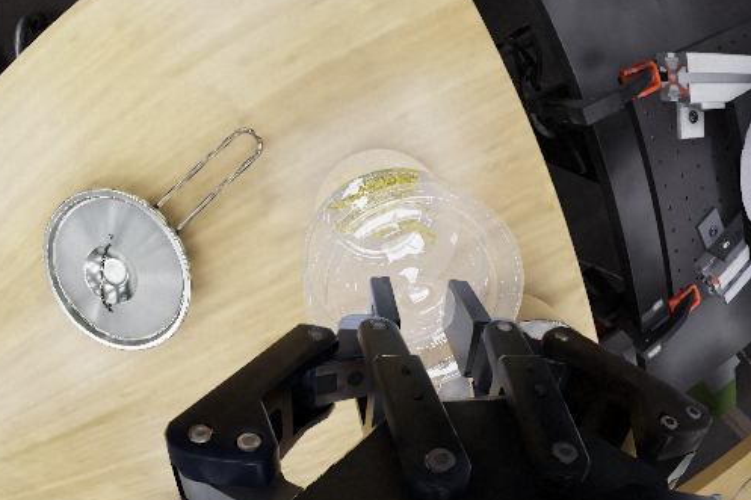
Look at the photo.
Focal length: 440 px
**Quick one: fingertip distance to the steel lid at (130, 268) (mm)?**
203 mm.

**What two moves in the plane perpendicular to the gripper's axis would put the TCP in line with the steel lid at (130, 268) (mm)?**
173 mm left and 28 mm down.

